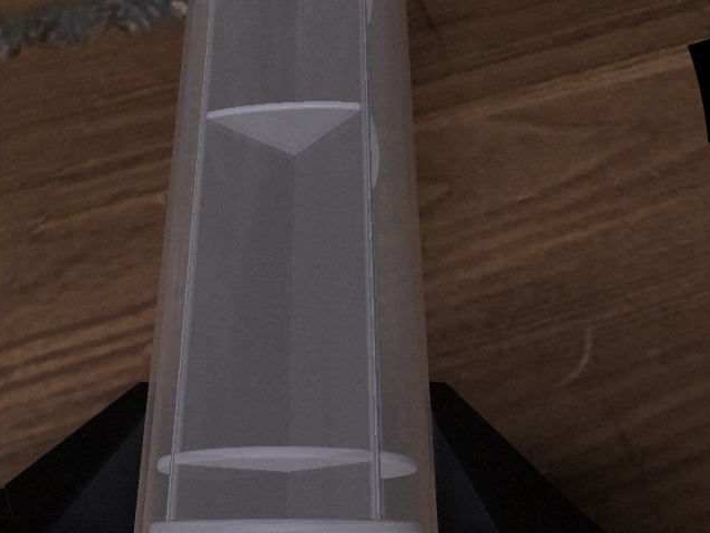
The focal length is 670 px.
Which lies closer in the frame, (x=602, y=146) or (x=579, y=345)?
(x=579, y=345)

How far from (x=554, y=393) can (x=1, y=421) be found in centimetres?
15.7

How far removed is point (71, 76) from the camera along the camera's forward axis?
0.230m

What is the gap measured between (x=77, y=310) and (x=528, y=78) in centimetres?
16.8

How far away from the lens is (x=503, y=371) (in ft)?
0.636

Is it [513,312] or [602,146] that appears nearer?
[513,312]

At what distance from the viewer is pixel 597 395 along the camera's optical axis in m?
0.192

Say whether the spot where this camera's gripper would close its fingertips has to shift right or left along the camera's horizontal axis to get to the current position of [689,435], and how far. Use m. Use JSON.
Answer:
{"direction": "right", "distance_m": 0.106}

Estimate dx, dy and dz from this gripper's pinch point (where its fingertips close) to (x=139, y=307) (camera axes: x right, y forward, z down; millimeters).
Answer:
(-51, 76, -14)

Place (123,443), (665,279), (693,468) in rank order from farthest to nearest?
(665,279), (693,468), (123,443)

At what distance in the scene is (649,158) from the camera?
223mm

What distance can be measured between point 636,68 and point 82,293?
200 millimetres

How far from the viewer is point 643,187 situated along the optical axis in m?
0.218

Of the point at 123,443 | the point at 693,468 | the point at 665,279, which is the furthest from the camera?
the point at 665,279

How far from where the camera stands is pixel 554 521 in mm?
82

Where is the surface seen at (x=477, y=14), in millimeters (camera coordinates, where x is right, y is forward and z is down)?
(45, 244, -91)

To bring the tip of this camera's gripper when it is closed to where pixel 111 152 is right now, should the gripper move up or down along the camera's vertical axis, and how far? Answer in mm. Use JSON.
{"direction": "up", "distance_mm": 63}

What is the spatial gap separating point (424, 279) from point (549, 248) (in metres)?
0.041

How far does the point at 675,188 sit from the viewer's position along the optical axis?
219 mm

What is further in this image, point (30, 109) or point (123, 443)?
point (30, 109)

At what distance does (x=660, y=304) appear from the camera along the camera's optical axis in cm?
20.3

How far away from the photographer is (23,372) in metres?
0.190

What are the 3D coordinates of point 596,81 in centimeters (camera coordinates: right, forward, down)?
(8.4, 23.4, -6.4)

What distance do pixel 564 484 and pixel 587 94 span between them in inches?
5.11

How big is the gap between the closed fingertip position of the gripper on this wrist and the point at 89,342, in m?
0.096

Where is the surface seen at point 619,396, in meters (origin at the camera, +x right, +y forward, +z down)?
(0.075, 0.192, 0.037)
